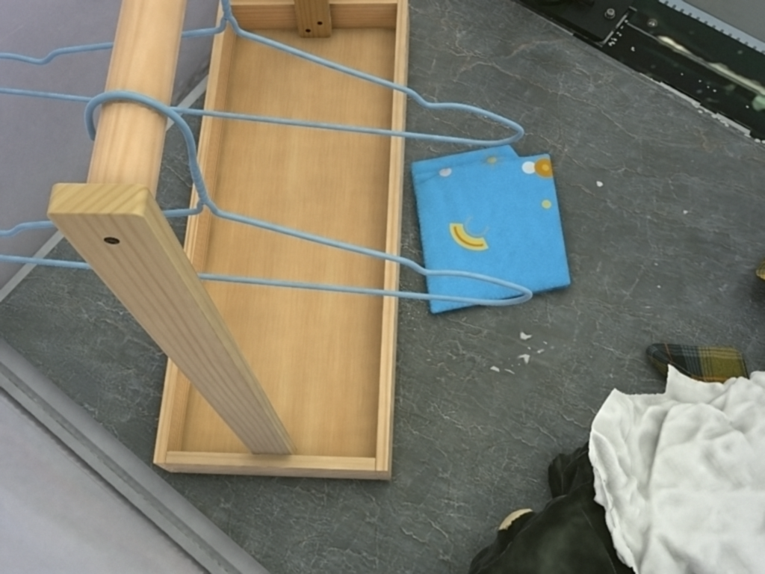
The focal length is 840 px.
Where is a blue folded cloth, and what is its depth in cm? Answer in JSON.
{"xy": [506, 224], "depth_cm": 93.9}
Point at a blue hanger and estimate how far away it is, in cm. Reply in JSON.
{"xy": [136, 96], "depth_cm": 36.2}
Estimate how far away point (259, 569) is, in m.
0.85
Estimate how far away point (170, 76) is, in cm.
38.3
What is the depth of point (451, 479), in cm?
85.6
